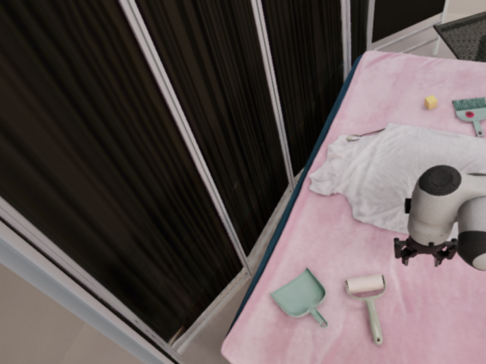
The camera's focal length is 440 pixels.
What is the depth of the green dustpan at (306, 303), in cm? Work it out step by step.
Real span ≈ 13.0 cm
Endpoints: (290, 316), (325, 289)
Span in the image = √((325 − 290)² + (316 − 289)²) = 44 px
Depth = focal length × real span / span in the image = 440 × 13.0 / 44 = 130.0 cm
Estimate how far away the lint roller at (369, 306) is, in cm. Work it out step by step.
Real span ≈ 19.2 cm
Endpoints: (364, 275), (375, 344)
Span in the image = √((375 − 364)² + (344 − 275)²) = 70 px
Depth = focal length × real span / span in the image = 440 × 19.2 / 70 = 120.7 cm
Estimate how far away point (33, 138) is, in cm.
100.1
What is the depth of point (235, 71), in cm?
150.4
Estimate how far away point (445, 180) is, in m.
0.78
